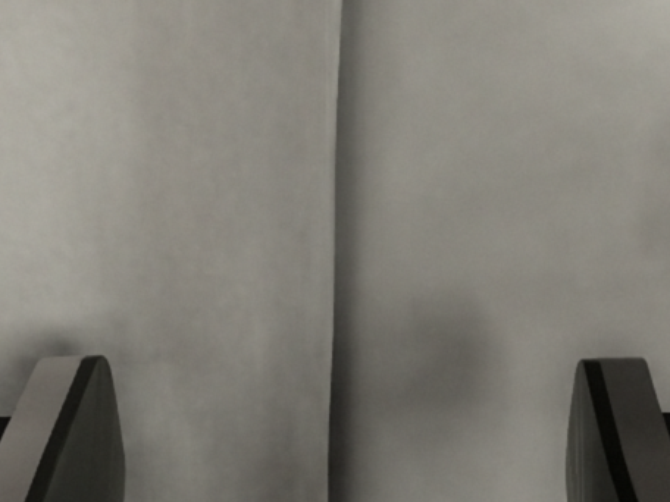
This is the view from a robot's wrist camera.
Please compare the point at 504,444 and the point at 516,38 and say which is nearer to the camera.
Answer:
The point at 516,38
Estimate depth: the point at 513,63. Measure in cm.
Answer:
12.9 centimeters
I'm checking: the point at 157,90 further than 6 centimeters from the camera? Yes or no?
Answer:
Yes
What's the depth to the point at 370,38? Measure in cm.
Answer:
12.8 centimeters
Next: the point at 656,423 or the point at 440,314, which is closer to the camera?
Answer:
The point at 656,423
